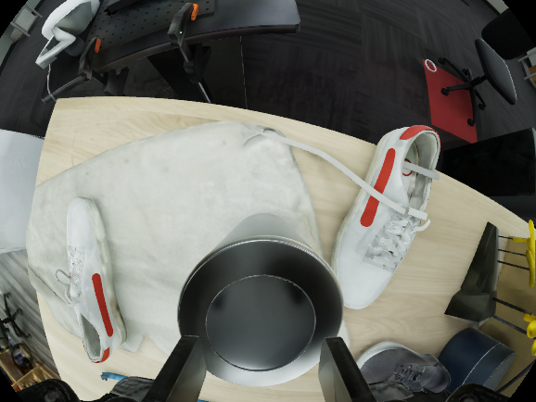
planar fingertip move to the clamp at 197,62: Left by 0.128 m; up by 0.333 m
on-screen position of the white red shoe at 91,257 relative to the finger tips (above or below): Above
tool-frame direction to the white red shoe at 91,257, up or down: Down
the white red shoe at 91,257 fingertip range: 0.264 m
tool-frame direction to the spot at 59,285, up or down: Down
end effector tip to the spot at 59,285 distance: 0.434 m
